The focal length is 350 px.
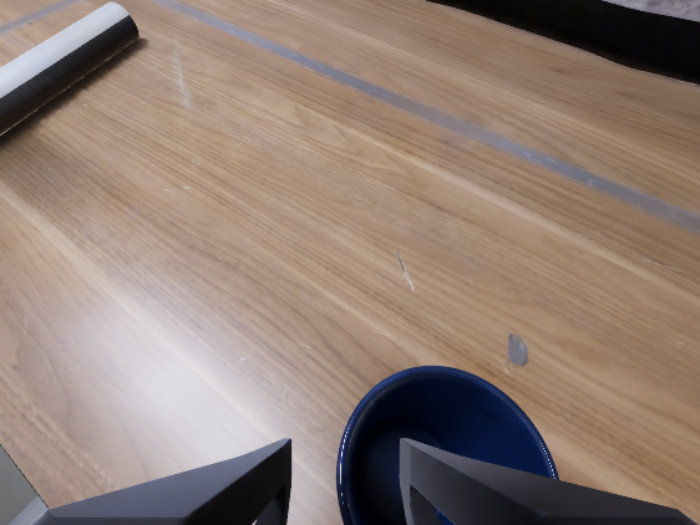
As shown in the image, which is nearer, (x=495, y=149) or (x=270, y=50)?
(x=495, y=149)

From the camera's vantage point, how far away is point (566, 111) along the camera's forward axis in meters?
0.423

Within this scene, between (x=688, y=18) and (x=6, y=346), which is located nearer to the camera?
(x=6, y=346)

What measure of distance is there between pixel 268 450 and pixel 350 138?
13.91 inches

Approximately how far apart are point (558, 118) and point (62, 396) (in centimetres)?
53.9

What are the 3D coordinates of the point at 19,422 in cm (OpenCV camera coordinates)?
(-22.4, 10.8, 22.6)

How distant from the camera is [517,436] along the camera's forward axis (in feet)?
0.501

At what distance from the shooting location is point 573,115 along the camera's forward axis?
1.377 feet

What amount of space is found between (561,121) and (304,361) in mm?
392

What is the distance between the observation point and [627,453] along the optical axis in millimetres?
236

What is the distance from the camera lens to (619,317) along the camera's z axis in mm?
287

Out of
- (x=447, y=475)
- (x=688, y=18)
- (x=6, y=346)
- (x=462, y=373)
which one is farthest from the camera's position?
(x=688, y=18)

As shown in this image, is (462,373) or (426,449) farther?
(462,373)

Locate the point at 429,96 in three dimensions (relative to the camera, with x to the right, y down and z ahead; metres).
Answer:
(0.094, -0.200, 0.430)

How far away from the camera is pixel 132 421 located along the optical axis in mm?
230

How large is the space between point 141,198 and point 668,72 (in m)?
0.638

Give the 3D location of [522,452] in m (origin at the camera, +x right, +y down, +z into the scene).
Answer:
(0.073, 0.081, 0.152)

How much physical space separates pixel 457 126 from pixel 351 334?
27.4cm

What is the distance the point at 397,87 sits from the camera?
43.7 cm

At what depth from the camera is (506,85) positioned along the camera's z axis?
447 mm

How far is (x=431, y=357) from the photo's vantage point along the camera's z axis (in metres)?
0.263

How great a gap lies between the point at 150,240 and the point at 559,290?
1.161 feet

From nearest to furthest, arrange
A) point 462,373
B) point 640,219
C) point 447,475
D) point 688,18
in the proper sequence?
point 447,475, point 462,373, point 640,219, point 688,18
